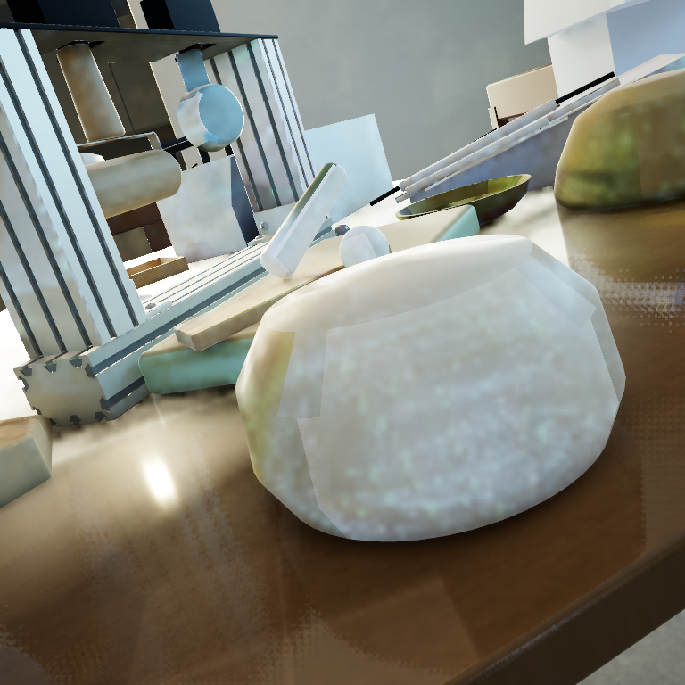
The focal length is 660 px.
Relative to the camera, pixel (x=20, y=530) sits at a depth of 33.5 centimetres.
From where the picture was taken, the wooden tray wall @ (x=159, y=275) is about 117.3 centimetres away.
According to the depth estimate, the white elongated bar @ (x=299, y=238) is 51.0 centimetres from the camera.
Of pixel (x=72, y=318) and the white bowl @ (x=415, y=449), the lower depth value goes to the white bowl @ (x=415, y=449).
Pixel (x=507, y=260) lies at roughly 24.0 centimetres from the camera.
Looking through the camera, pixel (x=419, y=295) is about 22.8 centimetres away.
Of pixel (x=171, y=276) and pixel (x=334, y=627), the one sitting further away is pixel (x=171, y=276).
